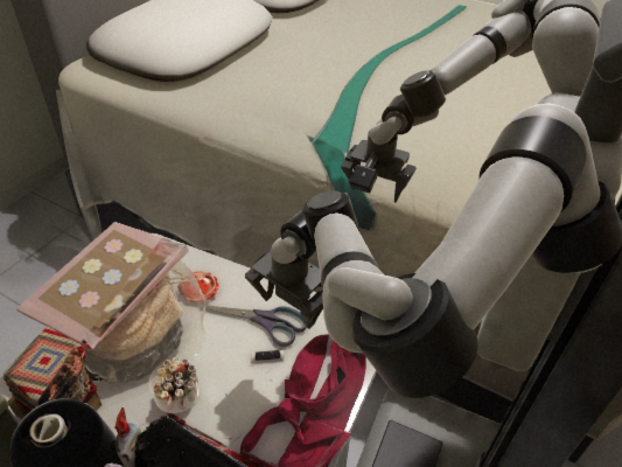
What distance separates the pink flowered packet at [86, 311] from the camera? A rough figure will do. Tell me briefly. Roughly 92cm from the viewpoint.
What distance separates the teal fabric strip at [341, 122] from the camera? A rough figure will do. Tell me briefly. Roughly 154cm from the viewpoint.
What distance separates the magenta fabric at [313, 429] from the camera? A rough figure will do. Tell me briefly. Roughly 91cm from the viewpoint.
What distance separates the spot at pixel [121, 279] from the camera? A rough figure will do. Tell me briefly. Roughly 97cm from the viewpoint.
What distance separates the spot at pixel [159, 398] from the camera? A rough figure will do. Tell me briefly. Roughly 93cm from the viewpoint.
What distance separates the spot at pixel [116, 29] from the camera? A rough figure will do. Tell me briefly. Roughly 171cm from the viewpoint.
